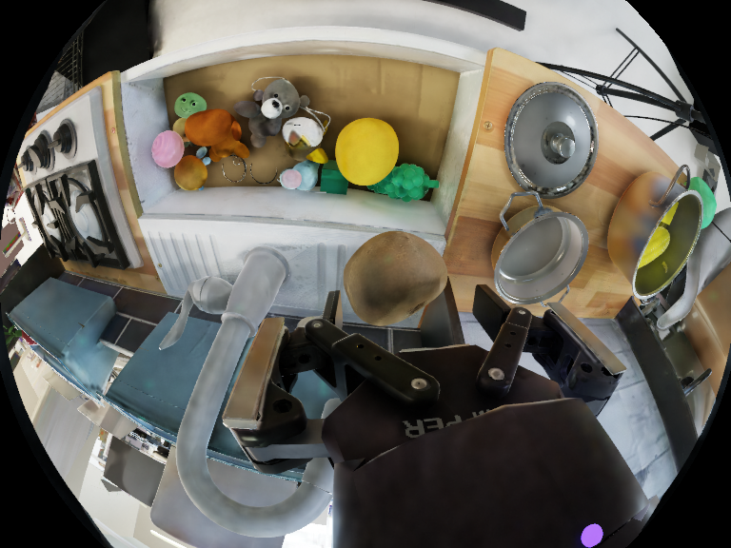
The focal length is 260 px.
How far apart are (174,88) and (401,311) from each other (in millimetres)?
337

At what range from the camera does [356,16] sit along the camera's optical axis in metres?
0.44

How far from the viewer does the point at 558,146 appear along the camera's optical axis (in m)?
0.14

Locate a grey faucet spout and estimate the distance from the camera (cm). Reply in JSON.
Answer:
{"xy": [215, 367], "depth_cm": 14.3}

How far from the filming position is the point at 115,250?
0.20m

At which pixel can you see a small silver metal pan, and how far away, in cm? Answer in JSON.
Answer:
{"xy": [543, 261], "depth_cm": 22.1}

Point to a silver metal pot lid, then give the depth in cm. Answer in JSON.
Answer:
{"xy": [566, 132], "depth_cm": 13.7}

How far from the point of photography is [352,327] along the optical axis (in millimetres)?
280

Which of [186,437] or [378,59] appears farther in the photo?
[378,59]

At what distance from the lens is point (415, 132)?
236mm

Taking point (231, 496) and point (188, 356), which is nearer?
point (188, 356)

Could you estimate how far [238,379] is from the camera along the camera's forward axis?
0.07 meters

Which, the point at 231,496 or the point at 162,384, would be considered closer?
the point at 162,384

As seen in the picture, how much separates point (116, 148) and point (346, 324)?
12.60 inches

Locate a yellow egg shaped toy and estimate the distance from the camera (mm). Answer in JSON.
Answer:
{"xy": [359, 148], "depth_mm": 203}

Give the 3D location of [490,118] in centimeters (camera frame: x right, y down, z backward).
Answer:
(8.9, -11.0, -14.7)

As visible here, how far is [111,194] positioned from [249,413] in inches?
11.59

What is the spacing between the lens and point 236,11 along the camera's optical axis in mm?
396

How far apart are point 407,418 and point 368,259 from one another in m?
0.12

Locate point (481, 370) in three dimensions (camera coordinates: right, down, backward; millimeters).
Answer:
(37, 31, -74)

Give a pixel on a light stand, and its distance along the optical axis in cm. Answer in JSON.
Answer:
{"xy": [563, 68], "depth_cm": 34.8}

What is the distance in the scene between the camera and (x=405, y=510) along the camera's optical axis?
2.8cm

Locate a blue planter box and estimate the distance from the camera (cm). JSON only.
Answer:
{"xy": [79, 340], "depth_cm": 16.0}
